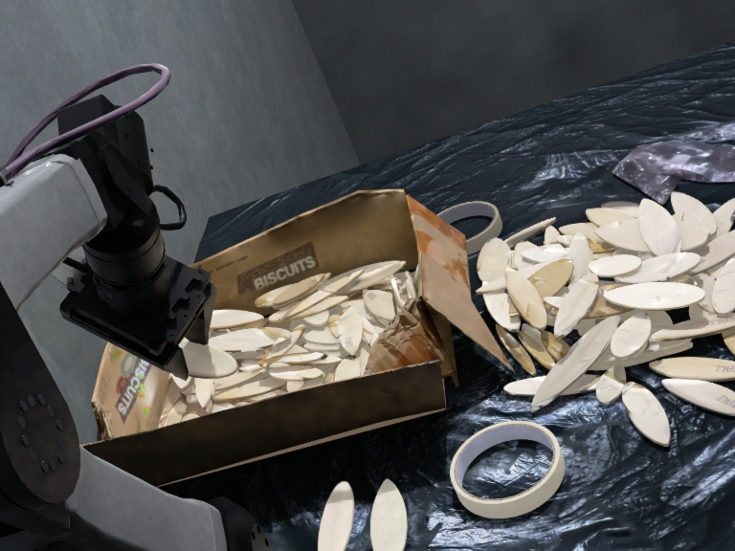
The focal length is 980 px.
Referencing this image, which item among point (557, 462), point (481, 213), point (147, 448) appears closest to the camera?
point (557, 462)

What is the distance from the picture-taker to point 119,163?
0.65m

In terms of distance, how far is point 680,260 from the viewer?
2.952 feet

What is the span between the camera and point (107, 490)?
1.707 feet

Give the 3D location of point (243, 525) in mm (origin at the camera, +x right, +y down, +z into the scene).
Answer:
(-84, 169, 664)

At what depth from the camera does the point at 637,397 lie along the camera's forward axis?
82.0 centimetres

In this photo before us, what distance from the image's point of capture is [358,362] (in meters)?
0.97

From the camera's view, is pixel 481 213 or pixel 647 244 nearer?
pixel 647 244

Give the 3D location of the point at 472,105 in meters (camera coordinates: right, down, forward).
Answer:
(0.288, -0.467, 2.698)

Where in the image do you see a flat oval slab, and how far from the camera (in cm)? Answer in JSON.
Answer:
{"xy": [501, 312], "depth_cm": 95.9}

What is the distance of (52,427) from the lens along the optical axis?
1.452 ft

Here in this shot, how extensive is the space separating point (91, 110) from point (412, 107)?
204.9 centimetres

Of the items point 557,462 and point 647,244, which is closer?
point 557,462

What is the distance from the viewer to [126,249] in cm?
68.3

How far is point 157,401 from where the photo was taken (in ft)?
3.49

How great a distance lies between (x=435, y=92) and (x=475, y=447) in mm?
1959

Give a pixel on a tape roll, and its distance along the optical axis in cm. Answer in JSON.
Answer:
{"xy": [495, 225], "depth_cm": 111.2}

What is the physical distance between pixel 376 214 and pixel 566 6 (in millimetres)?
1675

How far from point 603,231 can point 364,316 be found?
26.2 centimetres
